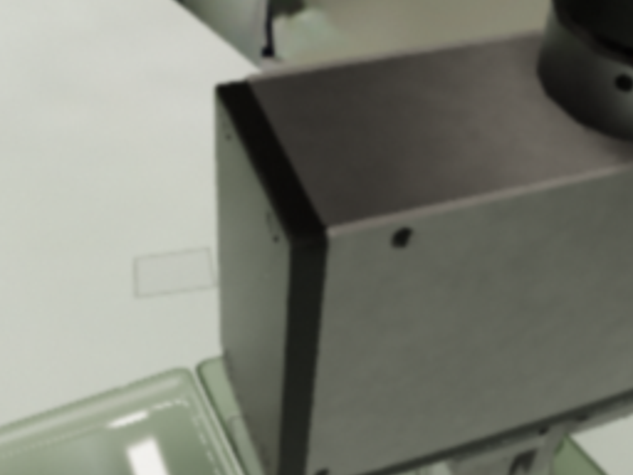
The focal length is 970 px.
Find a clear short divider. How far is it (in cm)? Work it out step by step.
Position in the image: (196, 275)
Endpoints: (133, 278), (212, 267)
Size in pixels = √((212 − 133)² + (278 − 267)²) = 80 px
True size ≈ 4.7 cm
Depth = focal length × true size / size in pixels = 970 × 4.7 / 80 = 57.0 cm
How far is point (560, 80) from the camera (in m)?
0.17
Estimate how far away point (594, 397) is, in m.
0.22
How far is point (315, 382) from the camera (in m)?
0.17
